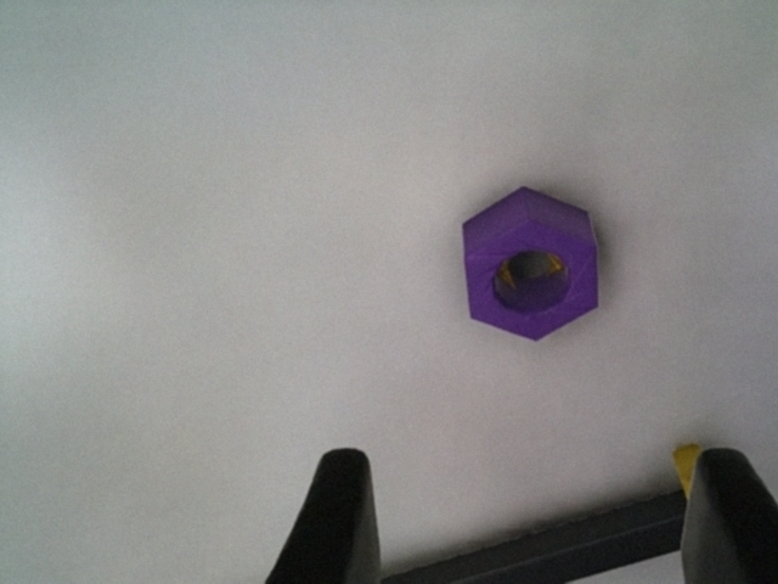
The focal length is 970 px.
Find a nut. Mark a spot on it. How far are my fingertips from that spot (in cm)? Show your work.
Where the fingertips would meet: at (529, 497), depth ≈ 13.0 cm
Nut: at (523, 225), depth ≈ 15.6 cm
Forward = object depth − fingertip depth = 15.6 − 13.0 = 2.6 cm
Right of the fingertips ≈ 0.1 cm
Down from the fingertips ≈ -3.8 cm
Straight-line distance = √(forward² + right² + down²) = √(2.6² + 0.1² + (-3.8)²) = 4.6 cm
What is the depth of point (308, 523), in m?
0.11
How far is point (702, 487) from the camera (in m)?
0.12
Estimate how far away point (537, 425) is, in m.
0.20
